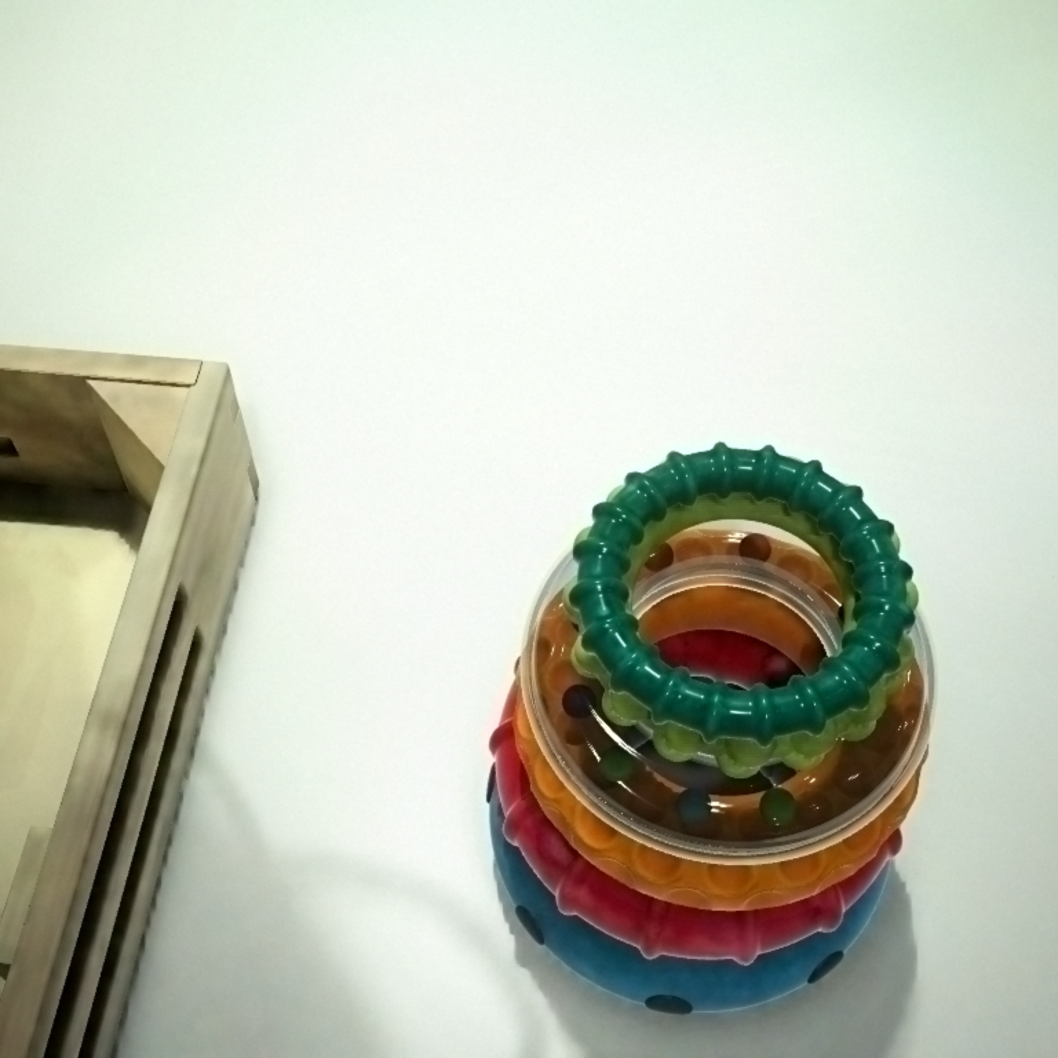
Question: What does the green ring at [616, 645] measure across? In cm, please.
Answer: Around 6.1 centimetres across.

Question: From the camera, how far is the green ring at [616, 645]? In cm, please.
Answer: Its depth is about 27.4 centimetres.

